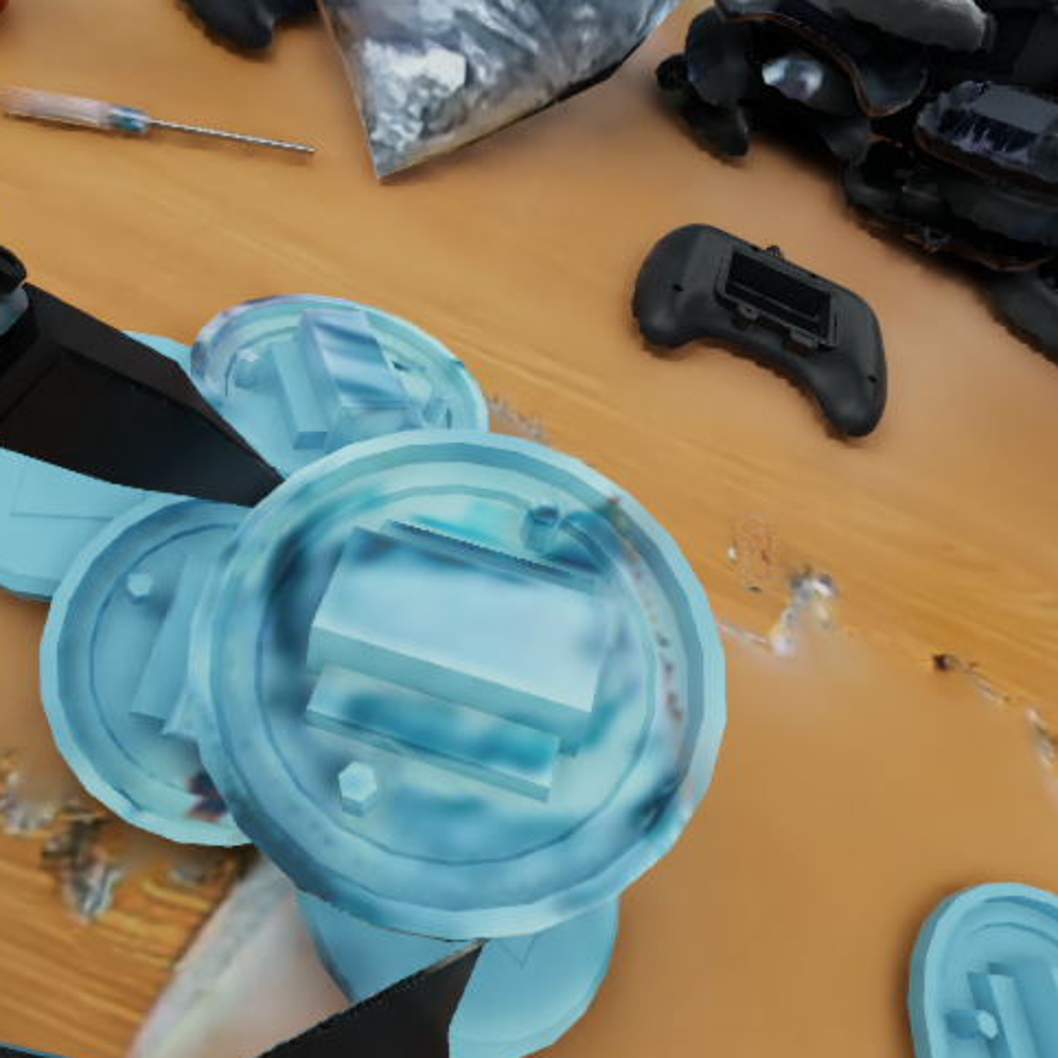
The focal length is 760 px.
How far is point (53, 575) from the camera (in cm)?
19.3
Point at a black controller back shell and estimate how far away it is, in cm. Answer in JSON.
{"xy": [734, 283], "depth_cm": 35.2}
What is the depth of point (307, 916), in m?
0.156
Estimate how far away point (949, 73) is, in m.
0.471
